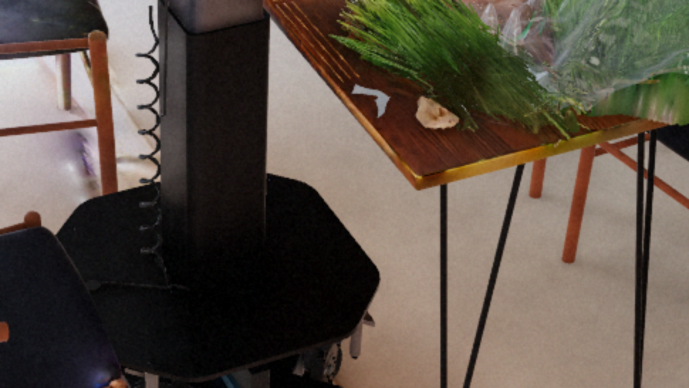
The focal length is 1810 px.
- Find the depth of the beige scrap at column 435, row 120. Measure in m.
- 2.65 metres
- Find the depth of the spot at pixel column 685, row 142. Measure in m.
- 3.21 metres
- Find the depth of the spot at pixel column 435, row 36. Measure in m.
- 2.78 metres
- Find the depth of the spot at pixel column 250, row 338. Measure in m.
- 3.01 metres
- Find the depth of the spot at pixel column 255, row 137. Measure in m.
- 2.95 metres
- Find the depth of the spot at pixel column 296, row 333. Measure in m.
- 3.03 metres
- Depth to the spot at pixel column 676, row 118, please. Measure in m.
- 2.71 metres
